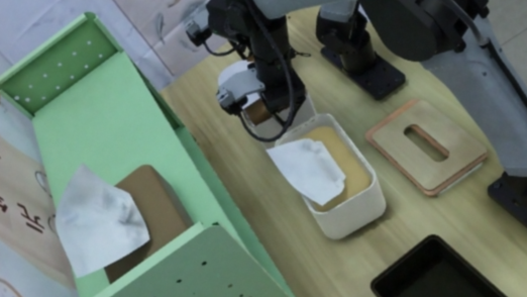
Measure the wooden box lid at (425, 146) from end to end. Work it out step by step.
Real size ~ 11.6 cm
Endpoints: (404, 169), (451, 120)
Apparent size = sqrt((451 - 404)**2 + (169 - 120)**2) = 68 px
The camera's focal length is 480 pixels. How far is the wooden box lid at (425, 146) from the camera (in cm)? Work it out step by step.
Distance = focal length * real size / apparent size = 480 * 11.6 / 68 = 81.9 cm
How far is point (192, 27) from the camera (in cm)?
87.5
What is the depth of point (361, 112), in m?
0.90
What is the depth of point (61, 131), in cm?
76.2
